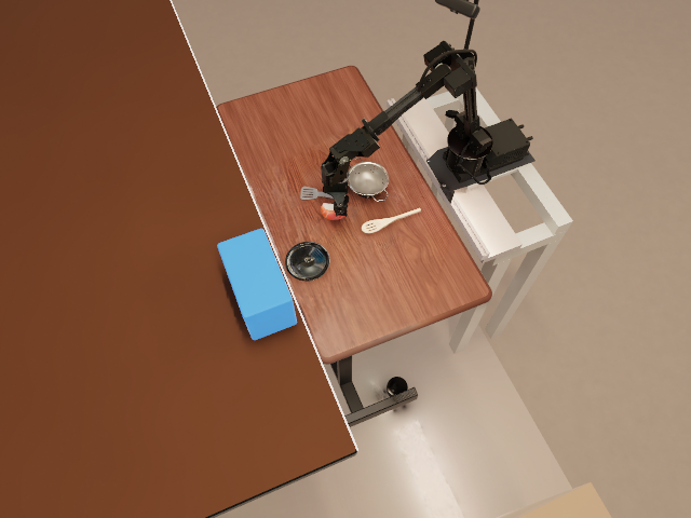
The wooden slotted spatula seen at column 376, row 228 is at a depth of 1.30 m.
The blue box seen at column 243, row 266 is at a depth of 1.02 m.
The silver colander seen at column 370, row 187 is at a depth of 1.34 m.
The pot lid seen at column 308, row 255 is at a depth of 1.26 m.
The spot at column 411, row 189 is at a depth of 1.35 m.
